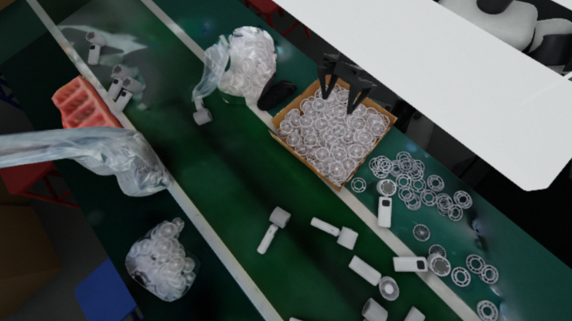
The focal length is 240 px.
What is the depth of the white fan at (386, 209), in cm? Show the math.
Actual size ≈ 15.5 cm
Endpoints: (386, 179), (386, 226)
Apparent size = 226 - 179 = 47 px
Distance from the camera = focal length * actual size / apparent size = 240 * 15.5 / 47 = 79.1 cm
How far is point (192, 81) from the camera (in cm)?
106.8
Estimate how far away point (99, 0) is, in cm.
129.0
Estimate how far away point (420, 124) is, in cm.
145.5
